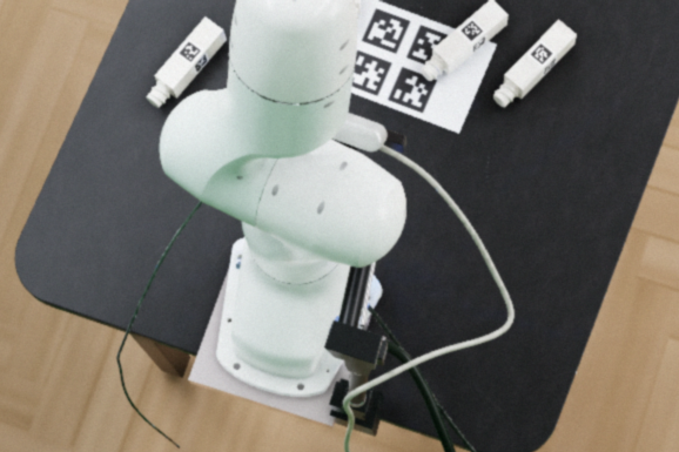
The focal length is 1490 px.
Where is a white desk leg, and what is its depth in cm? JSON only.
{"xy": [180, 75], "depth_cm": 184.7}
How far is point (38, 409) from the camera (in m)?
2.544
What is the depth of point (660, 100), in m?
1.847
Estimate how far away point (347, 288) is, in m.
1.518
